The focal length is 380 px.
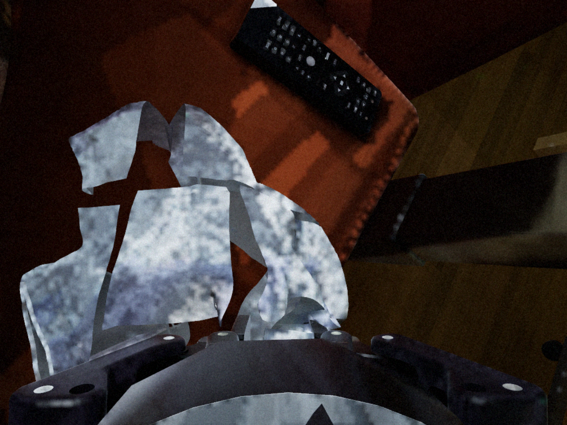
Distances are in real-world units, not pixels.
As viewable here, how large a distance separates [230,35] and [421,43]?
189mm

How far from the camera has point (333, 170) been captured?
377 mm

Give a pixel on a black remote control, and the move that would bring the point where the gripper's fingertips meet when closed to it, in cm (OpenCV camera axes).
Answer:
(335, 80), offset (5.2, -18.9, 17.6)

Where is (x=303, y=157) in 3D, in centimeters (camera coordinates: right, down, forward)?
(1.9, -5.2, 36.0)

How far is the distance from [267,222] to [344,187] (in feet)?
0.739

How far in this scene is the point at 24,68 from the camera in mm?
262

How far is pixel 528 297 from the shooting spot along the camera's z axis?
129.7 cm

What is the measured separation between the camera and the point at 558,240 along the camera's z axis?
240mm

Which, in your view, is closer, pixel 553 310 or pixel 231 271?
pixel 231 271

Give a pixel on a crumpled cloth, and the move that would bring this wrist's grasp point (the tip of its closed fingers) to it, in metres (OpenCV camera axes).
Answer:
[87, 316], offset (-0.078, -0.019, -0.037)

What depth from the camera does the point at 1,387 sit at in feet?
0.821

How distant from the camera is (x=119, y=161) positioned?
0.604ft

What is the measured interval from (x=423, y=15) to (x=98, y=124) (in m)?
0.302

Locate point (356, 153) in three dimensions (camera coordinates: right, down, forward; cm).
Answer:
(7.6, -6.2, 39.1)

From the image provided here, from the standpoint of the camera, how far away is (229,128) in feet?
1.071

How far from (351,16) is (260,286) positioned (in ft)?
0.985

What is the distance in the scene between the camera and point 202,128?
8.17 inches

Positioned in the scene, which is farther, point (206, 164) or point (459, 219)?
point (459, 219)

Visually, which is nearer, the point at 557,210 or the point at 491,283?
the point at 557,210
